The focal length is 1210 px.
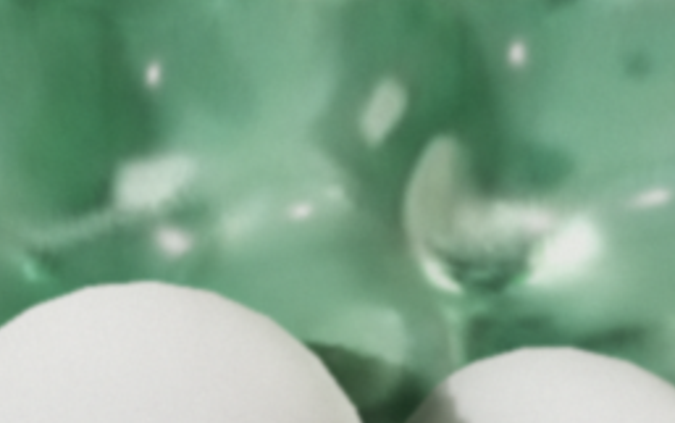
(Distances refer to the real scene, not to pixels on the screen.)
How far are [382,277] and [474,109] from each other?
36mm

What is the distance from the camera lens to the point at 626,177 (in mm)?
172

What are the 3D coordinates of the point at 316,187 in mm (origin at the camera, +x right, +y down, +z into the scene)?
(-3, -3, 163)

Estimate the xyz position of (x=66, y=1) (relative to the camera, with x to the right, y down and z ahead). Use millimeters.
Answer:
(-37, -29, 164)

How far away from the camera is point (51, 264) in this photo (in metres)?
0.164

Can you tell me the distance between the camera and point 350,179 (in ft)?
0.539

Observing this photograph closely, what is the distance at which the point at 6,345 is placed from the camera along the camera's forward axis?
93 millimetres

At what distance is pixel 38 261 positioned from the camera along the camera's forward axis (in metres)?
0.163

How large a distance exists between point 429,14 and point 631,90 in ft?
0.094

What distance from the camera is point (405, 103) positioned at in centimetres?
16.2

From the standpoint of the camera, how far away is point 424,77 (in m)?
0.163

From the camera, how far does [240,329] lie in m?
0.095

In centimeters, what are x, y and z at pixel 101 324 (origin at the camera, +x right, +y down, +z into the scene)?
(-1.8, 0.9, 9.2)

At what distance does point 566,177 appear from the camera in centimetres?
17.6
